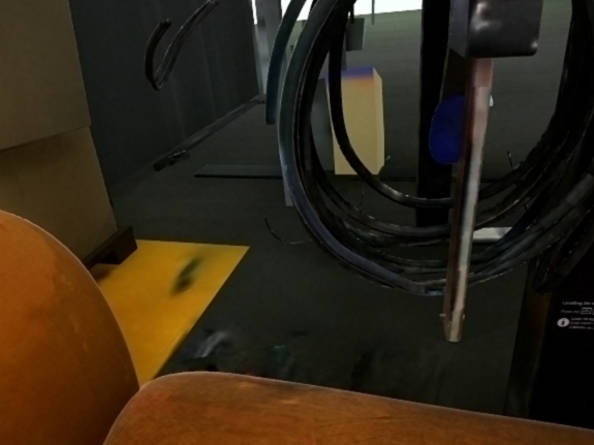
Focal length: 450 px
1. Check: the black cable at (559, 164) nearer than 49 cm to camera?
yes
2. Give me the depth of pixel (70, 317). A rough figure will do.
about 30 cm
3. What's the straight distance from pixel (530, 294) over to pixel (219, 258)? A rough figure will do.
about 107 cm
4. Can you tell me which is farther away, pixel (400, 362) or pixel (524, 209)?
pixel (524, 209)
5. Estimate how far the black cable at (559, 164) lies from pixel (70, 317) in the physical scene. A rough figure will do.
about 30 cm
